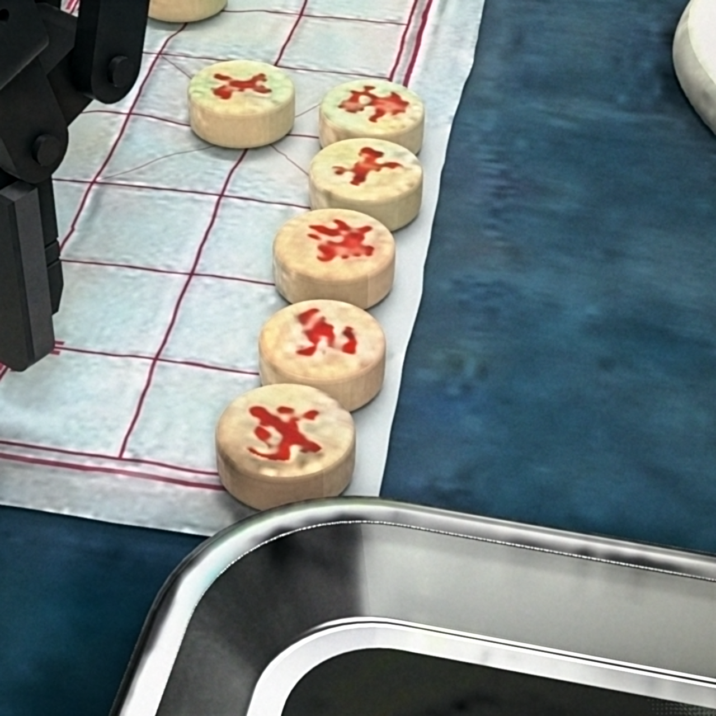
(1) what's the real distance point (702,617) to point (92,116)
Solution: 20.1 cm
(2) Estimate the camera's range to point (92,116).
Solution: 37.2 cm
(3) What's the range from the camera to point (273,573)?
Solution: 24.7 cm
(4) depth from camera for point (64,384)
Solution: 29.9 cm
